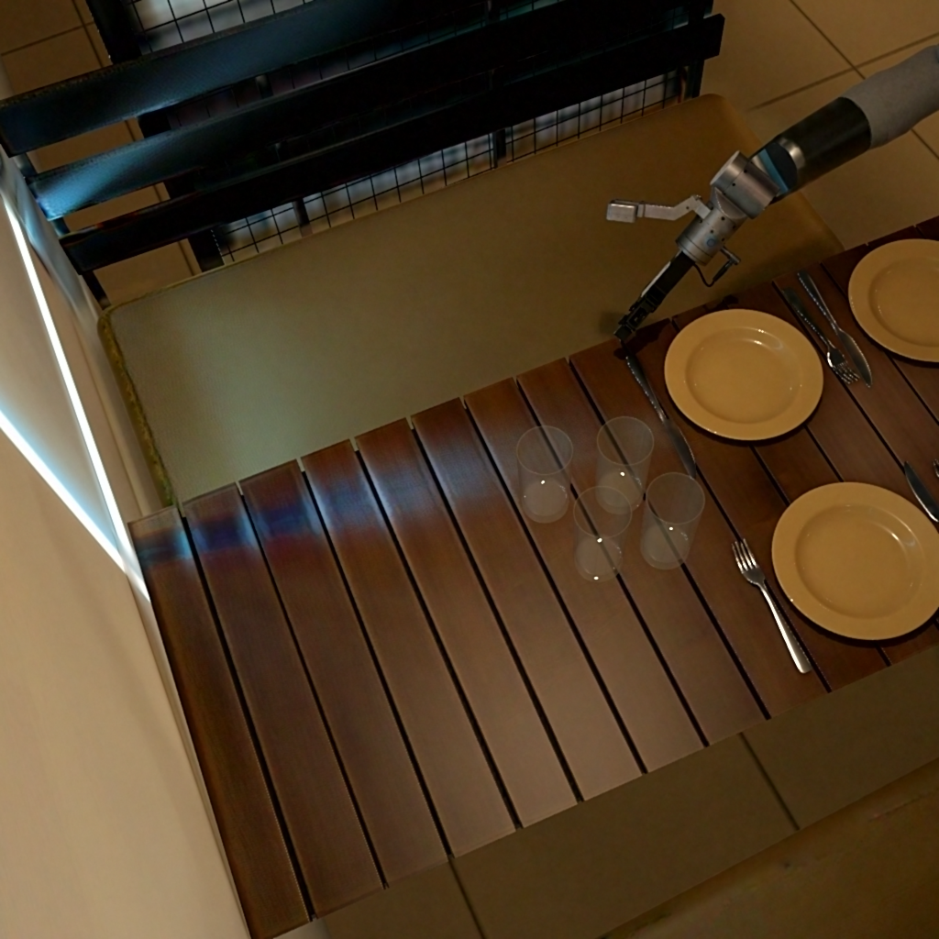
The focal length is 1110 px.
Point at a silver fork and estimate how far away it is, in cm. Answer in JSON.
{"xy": [834, 354], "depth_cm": 163.6}
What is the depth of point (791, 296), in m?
1.69
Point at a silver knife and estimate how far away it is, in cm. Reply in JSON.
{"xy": [689, 462], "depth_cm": 157.2}
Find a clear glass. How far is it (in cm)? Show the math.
Location: (553, 488)
Endpoints: (518, 474), (571, 474)
Apparent size = 571 − 518 = 53 px
True size ≈ 6.9 cm
Distance from the camera = focal length × true size / apparent size = 1110 × 6.9 / 53 = 144.5 cm
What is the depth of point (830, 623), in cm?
142.6
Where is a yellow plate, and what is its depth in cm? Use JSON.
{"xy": [871, 587], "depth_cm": 146.3}
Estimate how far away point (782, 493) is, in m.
1.54
